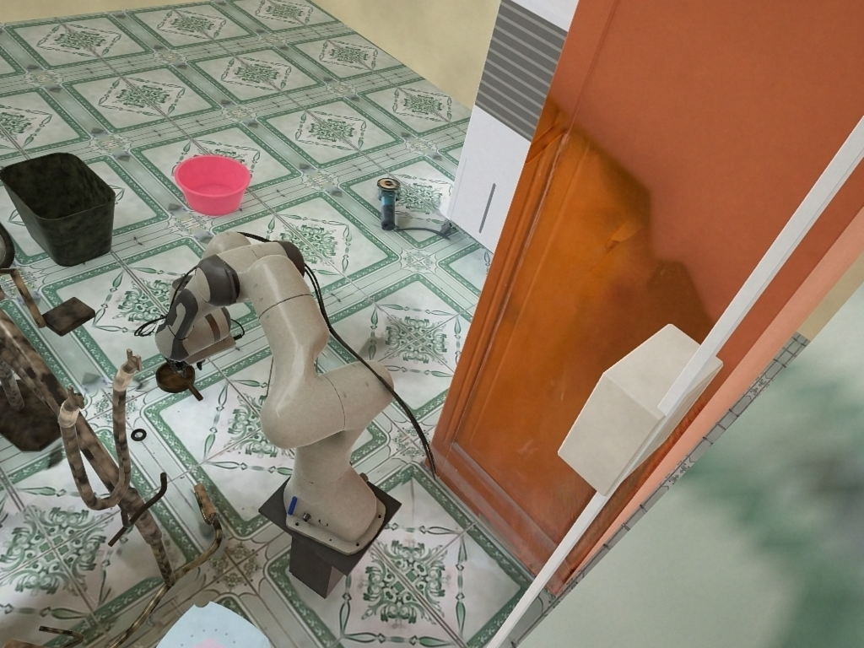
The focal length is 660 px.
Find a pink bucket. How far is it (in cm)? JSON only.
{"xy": [224, 191], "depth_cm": 262.8}
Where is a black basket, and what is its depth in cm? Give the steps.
Location: (48, 206)
Edge pixels: (41, 156), (96, 258)
Apparent size = √((96 - 41)² + (258 - 156)²) = 116 px
Physical size ≈ 38.2 cm
Distance = focal length × physical size / apparent size = 660 × 38.2 / 116 = 217.3 cm
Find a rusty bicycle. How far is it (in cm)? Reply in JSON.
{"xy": [29, 410], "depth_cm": 173.1}
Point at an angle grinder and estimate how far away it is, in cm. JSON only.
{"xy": [386, 188], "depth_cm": 276.4}
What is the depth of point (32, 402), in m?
1.748
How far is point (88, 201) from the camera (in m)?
2.296
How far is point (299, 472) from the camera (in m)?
1.300
